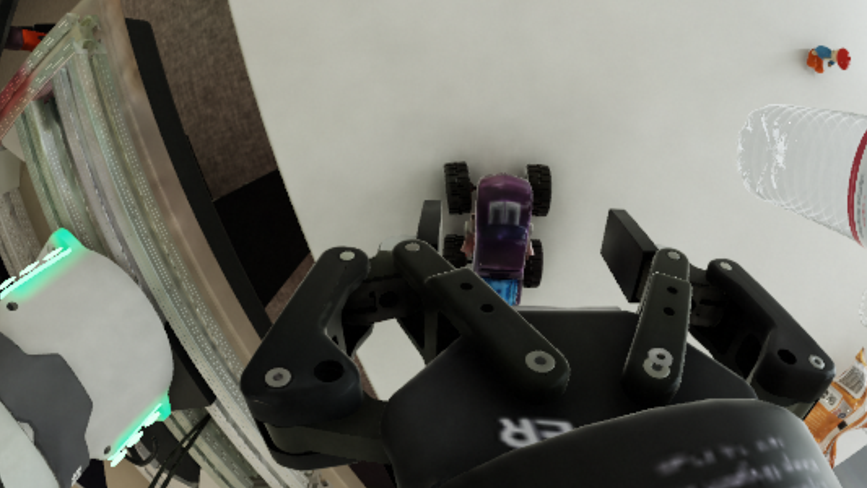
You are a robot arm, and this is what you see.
What distance is the purple toy car at <492, 239> from the robot's fingertips in cm?
2.0
Is the TCP nearer pixel <366, 83> or pixel <697, 44>?
pixel <366, 83>
